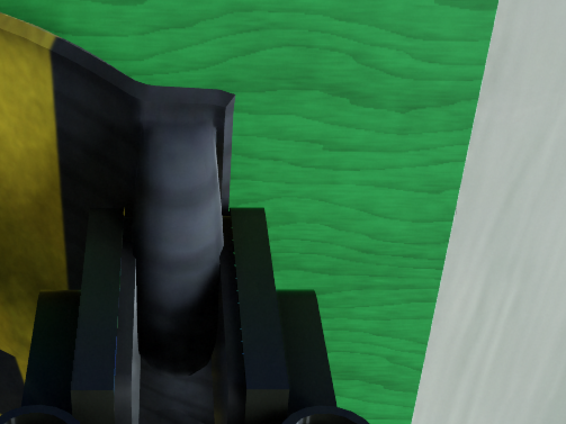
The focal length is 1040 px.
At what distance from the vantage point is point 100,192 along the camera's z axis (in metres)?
0.16

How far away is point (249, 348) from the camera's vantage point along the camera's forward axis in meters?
0.13

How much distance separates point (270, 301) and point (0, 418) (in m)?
0.04

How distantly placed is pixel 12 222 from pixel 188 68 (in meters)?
0.04

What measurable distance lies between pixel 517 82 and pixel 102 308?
187 mm

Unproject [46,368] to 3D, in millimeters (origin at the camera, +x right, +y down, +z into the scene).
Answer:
(-31, 20, 134)

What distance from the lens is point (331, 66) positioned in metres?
0.20

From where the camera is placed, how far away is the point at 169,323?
0.14 m

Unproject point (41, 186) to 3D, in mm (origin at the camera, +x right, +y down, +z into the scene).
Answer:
(-41, -4, 173)

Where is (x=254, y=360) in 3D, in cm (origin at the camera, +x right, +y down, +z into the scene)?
(-0.3, 1.8, 12.6)

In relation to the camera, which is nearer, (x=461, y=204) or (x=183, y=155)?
(x=183, y=155)

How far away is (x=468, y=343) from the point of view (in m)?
0.35

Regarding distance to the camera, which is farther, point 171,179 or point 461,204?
point 461,204

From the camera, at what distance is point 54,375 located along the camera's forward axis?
0.13m

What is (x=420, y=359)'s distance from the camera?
24.8 centimetres

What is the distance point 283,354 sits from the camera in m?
0.13

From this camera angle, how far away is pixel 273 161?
0.21 metres

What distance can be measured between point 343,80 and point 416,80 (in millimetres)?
14

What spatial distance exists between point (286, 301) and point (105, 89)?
40 millimetres

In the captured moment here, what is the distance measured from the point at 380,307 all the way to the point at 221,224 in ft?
0.32
